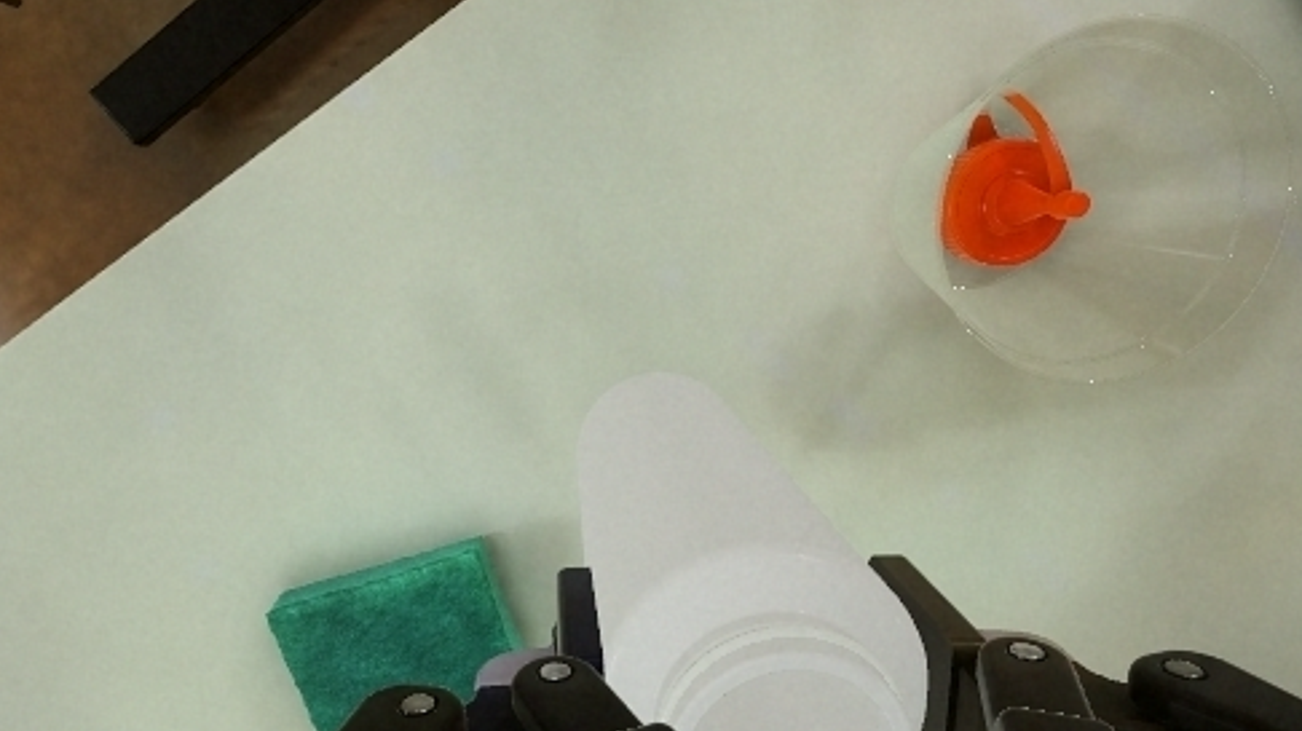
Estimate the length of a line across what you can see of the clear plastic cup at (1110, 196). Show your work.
Real span ~ 9.0 cm
Opposite edges: (1003, 72), (1226, 329)
Span in pixels = sqrt((1226 - 1003)**2 + (329 - 72)**2) = 340 px
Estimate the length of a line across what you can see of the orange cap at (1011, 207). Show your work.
Real span ~ 4.3 cm
Opposite edges: (967, 144), (1042, 251)
Span in pixels = sqrt((1042 - 967)**2 + (251 - 144)**2) = 131 px
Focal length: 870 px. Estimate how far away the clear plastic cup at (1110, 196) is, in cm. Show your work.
Distance from the camera = focal length * real span / span in pixels = 870 * 9.0 / 340 = 23.0 cm
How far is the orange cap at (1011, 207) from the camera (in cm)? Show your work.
Distance from the camera = focal length * real span / span in pixels = 870 * 4.3 / 131 = 28.6 cm
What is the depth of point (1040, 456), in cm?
32.4
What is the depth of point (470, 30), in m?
0.284
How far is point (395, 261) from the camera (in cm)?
30.2
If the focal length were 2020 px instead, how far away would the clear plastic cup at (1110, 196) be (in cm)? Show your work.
Distance from the camera = focal length * real span / span in pixels = 2020 * 9.0 / 340 = 53.5 cm
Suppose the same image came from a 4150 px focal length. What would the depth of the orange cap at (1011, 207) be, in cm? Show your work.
Distance from the camera = focal length * real span / span in pixels = 4150 * 4.3 / 131 = 136.2 cm
